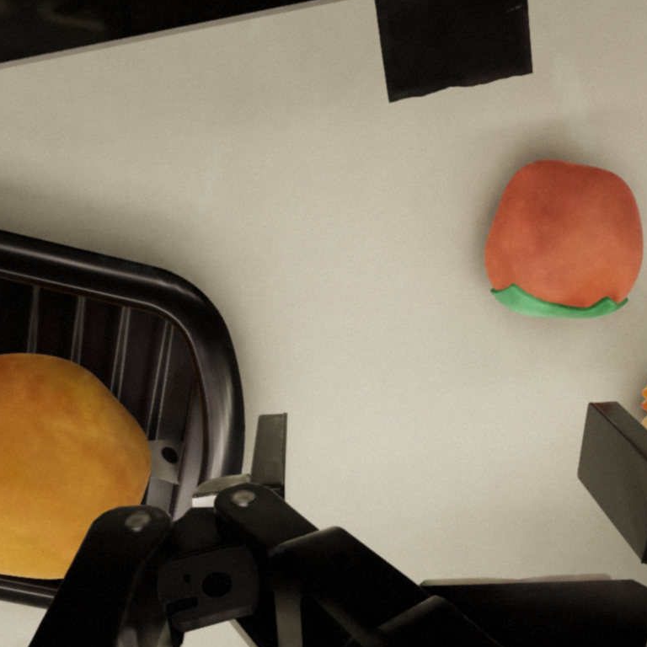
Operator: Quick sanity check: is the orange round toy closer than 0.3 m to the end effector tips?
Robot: yes
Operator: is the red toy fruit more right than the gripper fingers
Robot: yes
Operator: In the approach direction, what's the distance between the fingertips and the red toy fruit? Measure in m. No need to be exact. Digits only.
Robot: 0.05
